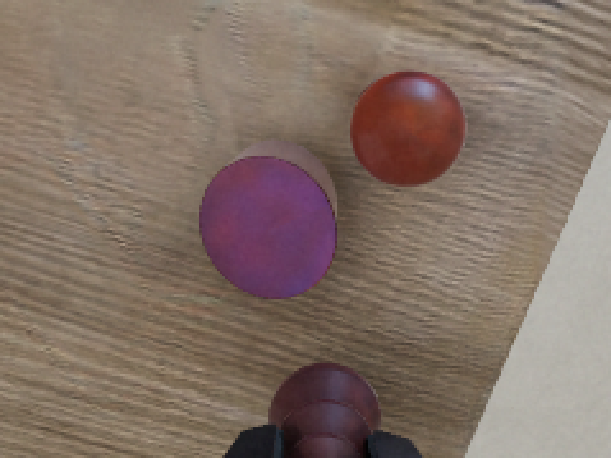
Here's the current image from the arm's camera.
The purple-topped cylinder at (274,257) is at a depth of 167 mm.
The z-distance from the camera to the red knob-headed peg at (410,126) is 138 mm.
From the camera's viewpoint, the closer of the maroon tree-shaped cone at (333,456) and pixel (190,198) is the maroon tree-shaped cone at (333,456).
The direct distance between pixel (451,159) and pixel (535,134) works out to 64 mm.
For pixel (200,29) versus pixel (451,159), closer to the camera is pixel (451,159).
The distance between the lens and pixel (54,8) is 191 mm.
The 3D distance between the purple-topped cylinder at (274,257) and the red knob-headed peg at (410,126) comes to 54 mm.
